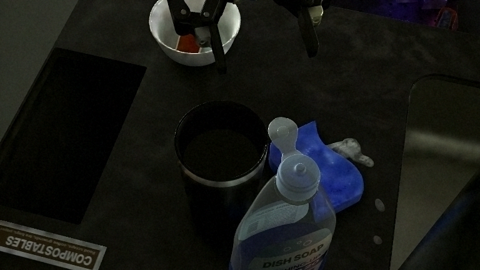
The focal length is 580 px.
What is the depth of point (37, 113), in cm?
87.1
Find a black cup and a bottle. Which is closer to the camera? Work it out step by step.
Black cup: pixel (219, 151), depth ≈ 56.7 cm
Bottle: pixel (277, 222), depth ≈ 45.7 cm
Depths: 45.7 < 56.7
Closer to the camera: bottle
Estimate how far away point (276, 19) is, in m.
0.82
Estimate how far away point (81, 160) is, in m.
1.07
